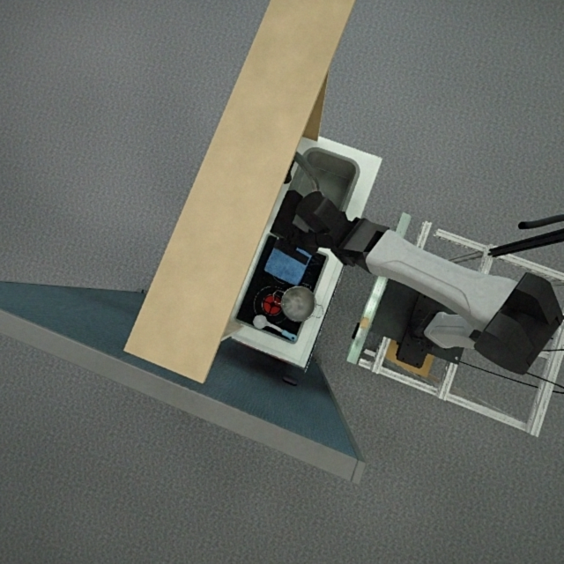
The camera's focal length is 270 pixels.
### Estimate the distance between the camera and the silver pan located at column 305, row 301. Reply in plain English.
Approximately 2.5ft.

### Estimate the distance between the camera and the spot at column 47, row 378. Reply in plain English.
Approximately 4.7ft.

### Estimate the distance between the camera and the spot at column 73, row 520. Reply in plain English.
Approximately 4.5ft.

